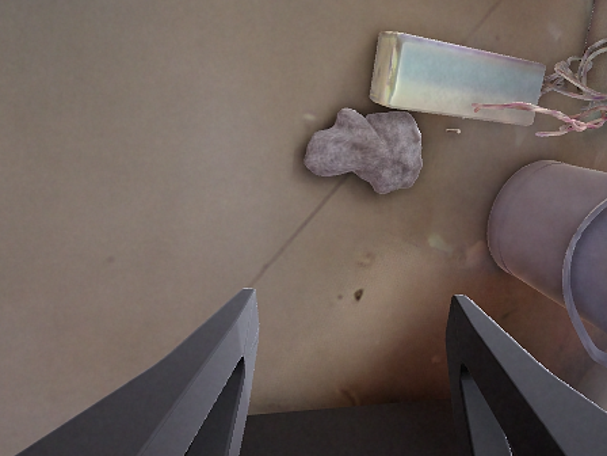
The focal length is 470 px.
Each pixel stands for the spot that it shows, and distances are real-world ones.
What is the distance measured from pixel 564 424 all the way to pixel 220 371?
5.4 centimetres

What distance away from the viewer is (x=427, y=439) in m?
0.47

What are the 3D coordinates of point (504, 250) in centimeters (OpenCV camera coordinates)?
(22.2, 2.4, 50.1)

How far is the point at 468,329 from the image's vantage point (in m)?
0.09

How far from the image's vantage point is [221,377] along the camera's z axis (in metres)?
0.09

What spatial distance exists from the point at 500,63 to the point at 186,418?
0.43 meters

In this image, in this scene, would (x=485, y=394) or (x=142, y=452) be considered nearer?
(x=142, y=452)

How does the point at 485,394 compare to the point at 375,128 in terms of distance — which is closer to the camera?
the point at 485,394

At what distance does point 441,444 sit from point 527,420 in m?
0.45

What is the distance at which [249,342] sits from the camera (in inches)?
4.17

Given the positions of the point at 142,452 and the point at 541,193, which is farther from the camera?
the point at 541,193

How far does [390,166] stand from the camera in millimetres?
424

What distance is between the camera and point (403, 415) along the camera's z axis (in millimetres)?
494

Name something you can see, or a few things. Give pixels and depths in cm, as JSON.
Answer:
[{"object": "pale power strip", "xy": [480, 82], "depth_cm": 41.2}, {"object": "grey cloth", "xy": [399, 141], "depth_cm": 41.5}]

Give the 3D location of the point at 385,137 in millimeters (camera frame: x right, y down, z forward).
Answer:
(74, -81, 412)

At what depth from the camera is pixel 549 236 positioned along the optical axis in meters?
0.44

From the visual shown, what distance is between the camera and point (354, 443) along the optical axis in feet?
1.45

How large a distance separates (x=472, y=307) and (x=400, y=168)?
1.137 feet
